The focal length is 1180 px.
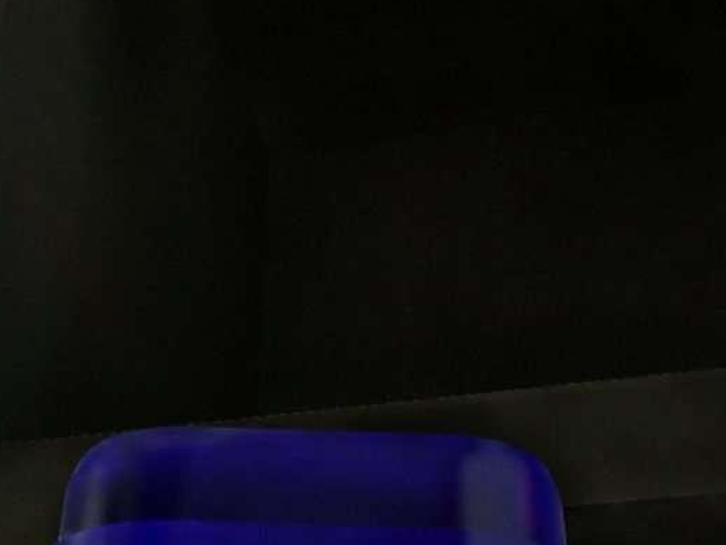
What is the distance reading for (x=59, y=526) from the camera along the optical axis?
17.2 cm

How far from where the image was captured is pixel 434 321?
1.369ft

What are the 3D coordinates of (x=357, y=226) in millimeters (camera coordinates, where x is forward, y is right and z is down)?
(448, -2, -17)

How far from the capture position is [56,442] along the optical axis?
0.593ft

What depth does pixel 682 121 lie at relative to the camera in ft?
1.47

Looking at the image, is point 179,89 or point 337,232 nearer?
point 179,89

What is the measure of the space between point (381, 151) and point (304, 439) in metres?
0.34

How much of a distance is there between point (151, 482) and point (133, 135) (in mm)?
197

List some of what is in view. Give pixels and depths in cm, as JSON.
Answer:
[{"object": "blue container", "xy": [259, 488], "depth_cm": 13.2}]

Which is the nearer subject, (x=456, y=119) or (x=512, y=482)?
(x=512, y=482)

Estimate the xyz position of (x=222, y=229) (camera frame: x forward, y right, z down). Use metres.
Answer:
(0.393, -0.047, -0.014)

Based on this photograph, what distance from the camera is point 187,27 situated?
381 millimetres

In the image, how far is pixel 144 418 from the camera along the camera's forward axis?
0.975 feet

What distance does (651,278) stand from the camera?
0.41m

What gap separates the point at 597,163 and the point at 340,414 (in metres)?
0.29

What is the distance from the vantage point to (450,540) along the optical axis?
13.0 centimetres

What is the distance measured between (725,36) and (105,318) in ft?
0.86

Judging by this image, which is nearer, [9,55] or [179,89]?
[9,55]
